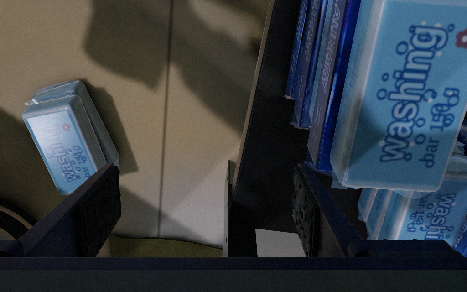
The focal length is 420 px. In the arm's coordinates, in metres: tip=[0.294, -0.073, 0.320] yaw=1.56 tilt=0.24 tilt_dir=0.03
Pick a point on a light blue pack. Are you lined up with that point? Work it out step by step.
Light blue pack: at (62, 134)
Where the gripper would land: (218, 45)
Offset right in the picture ≈ -0.149 m
Offset up in the picture ≈ -0.071 m
Picture right, in the arm's axes = (cos(yaw), sin(yaw)) = (cos(1.56), sin(1.56)) = (0.011, 1.000)
Picture up, in the arm's axes = (-sin(yaw), cos(yaw)) = (-1.000, 0.011)
Move = offset right × picture right + offset up × picture up = -0.149 × (0.011, 1.000) + (-0.071) × (-1.000, 0.011) = (0.069, -0.150) m
Goal = tip + move = (0.294, -0.073) + (0.069, -0.150) = (0.363, -0.223) m
Length of the move = √(0.069² + (-0.150)²) = 0.165 m
Lined up (within 0.02 m)? 0.165 ≥ 0.02, so no
